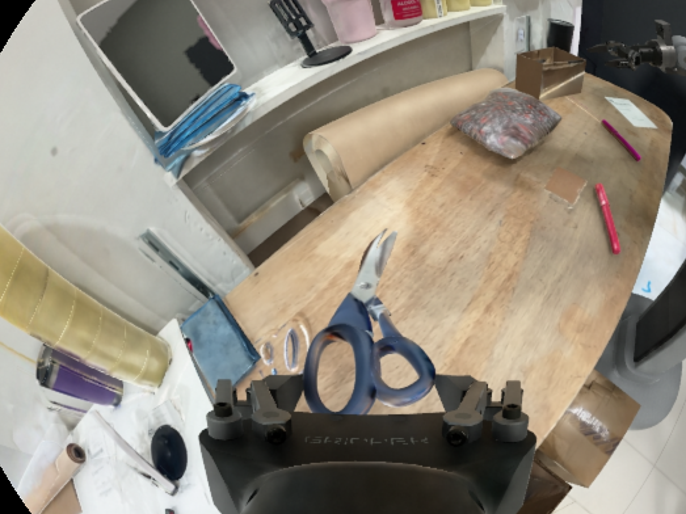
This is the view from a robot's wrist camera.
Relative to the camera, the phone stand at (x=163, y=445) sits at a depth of 12.7 inches.
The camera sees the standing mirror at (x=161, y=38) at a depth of 10.1 inches.
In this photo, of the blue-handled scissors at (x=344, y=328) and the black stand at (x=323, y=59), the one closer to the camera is the blue-handled scissors.
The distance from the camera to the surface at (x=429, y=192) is 17.7 inches.
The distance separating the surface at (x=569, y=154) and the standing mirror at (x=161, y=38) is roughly 27.0 inches.
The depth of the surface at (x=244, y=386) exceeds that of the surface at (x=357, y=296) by 5.3 inches.
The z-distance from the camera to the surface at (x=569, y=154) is 16.1 inches.
